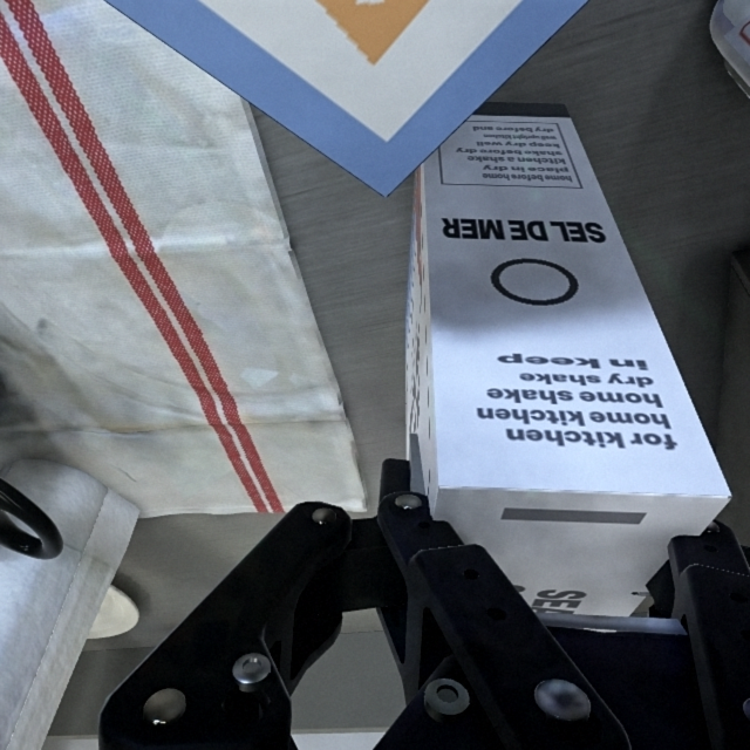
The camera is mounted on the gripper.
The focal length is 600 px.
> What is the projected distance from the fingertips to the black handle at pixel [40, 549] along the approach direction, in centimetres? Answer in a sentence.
The forward offset of the black handle at pixel [40, 549] from the gripper's fingertips along the gripper's pointing direction is 12 centimetres.
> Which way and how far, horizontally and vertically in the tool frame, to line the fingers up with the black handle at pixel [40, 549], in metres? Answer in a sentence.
The sideways and vertical offset from the gripper's axis to the black handle at pixel [40, 549] is 0.22 metres left and 0.11 metres down.
